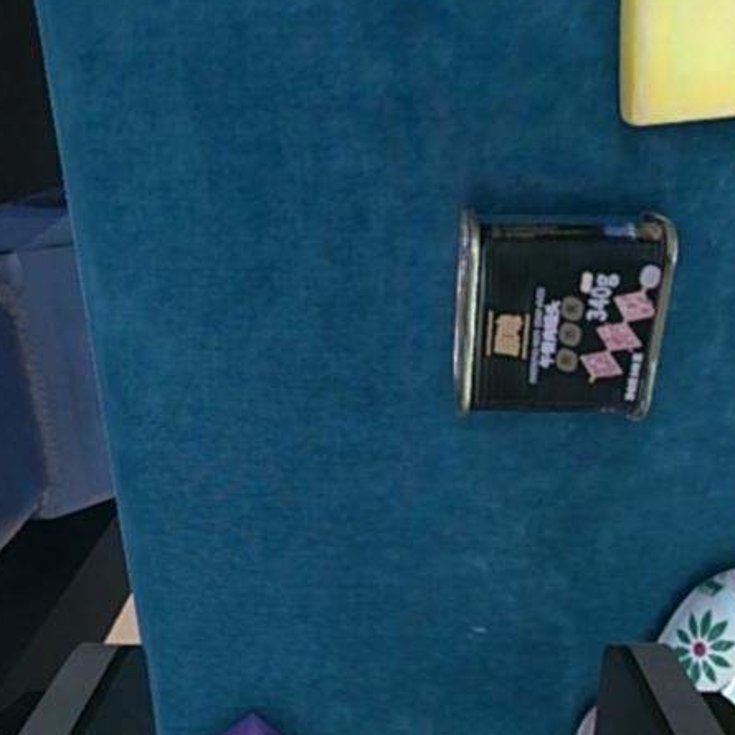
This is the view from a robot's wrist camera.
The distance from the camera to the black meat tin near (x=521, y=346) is 12.4 in.
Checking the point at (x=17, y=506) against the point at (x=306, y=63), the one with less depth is the point at (x=306, y=63).
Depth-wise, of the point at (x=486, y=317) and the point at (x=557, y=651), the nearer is the point at (x=486, y=317).
